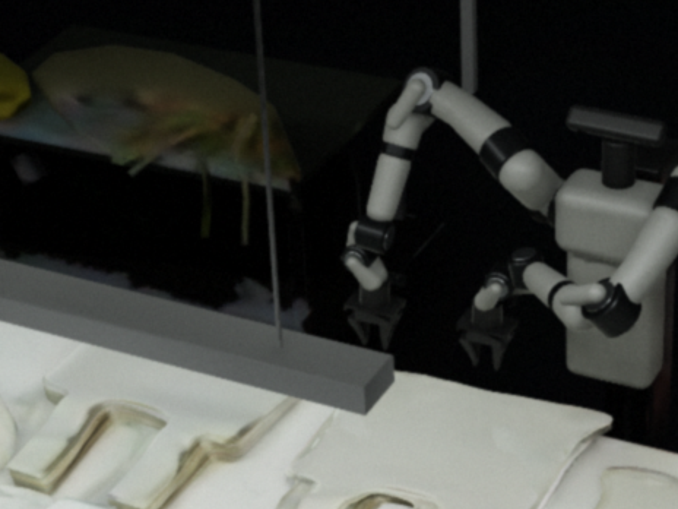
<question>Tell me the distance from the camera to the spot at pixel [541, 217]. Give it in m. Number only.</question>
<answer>4.36</answer>
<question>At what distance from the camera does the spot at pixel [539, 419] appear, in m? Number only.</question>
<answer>4.46</answer>
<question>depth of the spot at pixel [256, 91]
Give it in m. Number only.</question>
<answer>6.08</answer>
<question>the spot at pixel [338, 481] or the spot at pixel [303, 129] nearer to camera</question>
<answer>spot at pixel [338, 481]</answer>
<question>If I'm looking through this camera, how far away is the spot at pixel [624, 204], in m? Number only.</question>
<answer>4.20</answer>
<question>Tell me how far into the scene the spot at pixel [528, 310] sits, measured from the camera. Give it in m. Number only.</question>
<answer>6.17</answer>
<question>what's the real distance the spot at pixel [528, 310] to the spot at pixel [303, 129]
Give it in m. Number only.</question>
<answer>0.79</answer>
